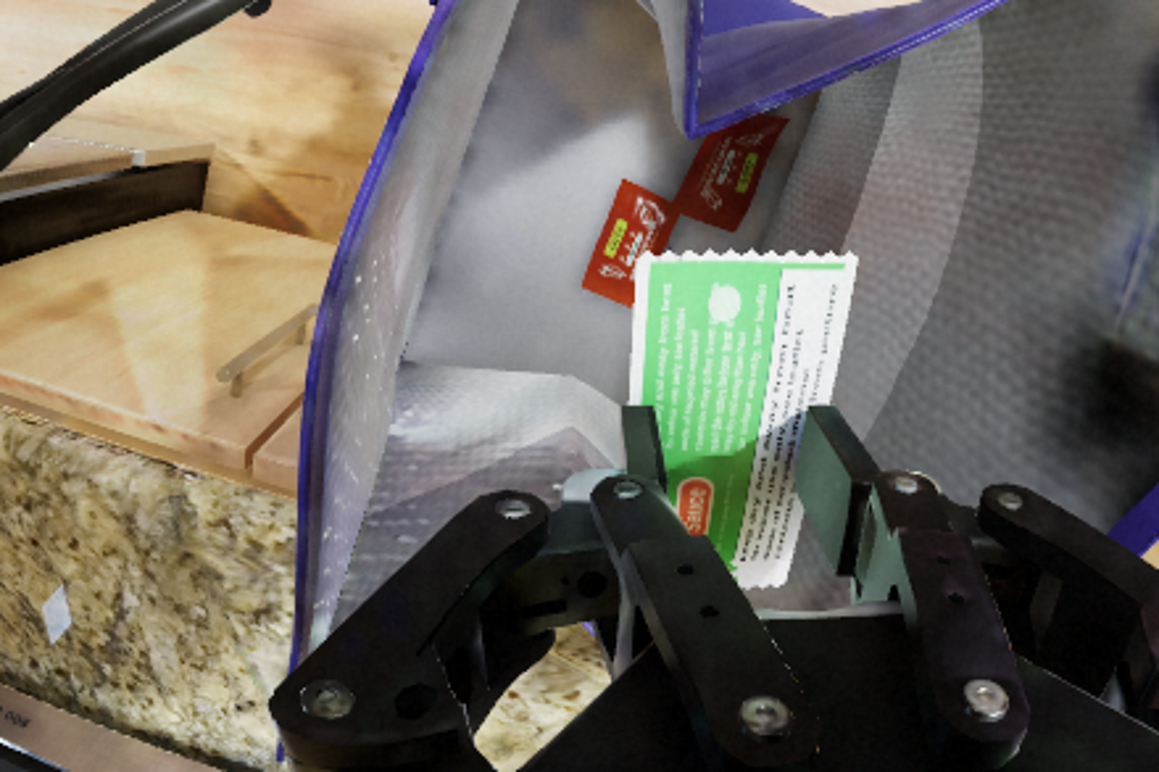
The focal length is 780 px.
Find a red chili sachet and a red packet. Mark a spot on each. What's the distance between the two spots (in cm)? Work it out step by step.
Red chili sachet: at (720, 185), depth ≈ 48.3 cm
Red packet: at (628, 235), depth ≈ 49.6 cm
Difference across the image ≈ 6.9 cm
Depth difference = 49.6 - 48.3 = 1.3 cm
Total distance = √(difference across the image² + depth difference²) = √(6.9² + 1.3²) = 7.0 cm
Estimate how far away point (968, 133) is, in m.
0.303
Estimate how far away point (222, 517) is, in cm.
38.2
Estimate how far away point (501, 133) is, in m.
0.480
